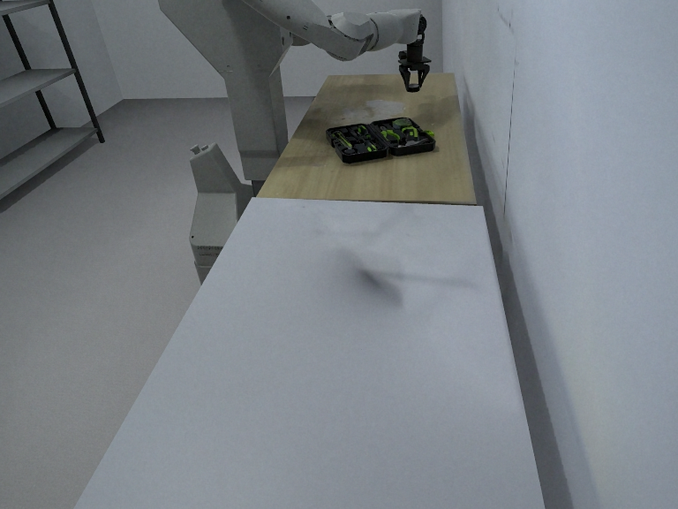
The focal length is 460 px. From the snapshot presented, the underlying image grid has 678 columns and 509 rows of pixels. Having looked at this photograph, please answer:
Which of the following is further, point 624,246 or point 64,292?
point 64,292

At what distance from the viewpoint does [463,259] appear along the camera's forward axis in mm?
1006

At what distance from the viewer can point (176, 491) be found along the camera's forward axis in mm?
624

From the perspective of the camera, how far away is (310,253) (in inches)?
41.44

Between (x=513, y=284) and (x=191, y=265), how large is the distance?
165.5 centimetres

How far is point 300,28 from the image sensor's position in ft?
4.070

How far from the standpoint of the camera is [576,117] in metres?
0.628

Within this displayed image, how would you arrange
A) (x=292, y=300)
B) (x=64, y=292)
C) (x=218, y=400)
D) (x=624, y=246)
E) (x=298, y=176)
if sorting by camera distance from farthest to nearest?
(x=64, y=292) > (x=298, y=176) > (x=292, y=300) > (x=218, y=400) > (x=624, y=246)

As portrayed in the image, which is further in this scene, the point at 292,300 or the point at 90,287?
the point at 90,287

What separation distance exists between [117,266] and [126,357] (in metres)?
0.672

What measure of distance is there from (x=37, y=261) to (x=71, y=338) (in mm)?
727

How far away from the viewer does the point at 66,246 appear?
2523 millimetres

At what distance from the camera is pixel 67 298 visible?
2.161 meters

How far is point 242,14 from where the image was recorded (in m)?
1.453

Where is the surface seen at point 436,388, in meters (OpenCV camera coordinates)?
(0.156, 0.214, 0.738)

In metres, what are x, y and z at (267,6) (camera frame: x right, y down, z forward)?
(-0.191, -0.658, 1.228)

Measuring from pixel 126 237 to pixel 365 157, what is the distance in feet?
5.622

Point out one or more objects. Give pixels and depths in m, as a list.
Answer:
- black tool case (341, 150): 1.430 m
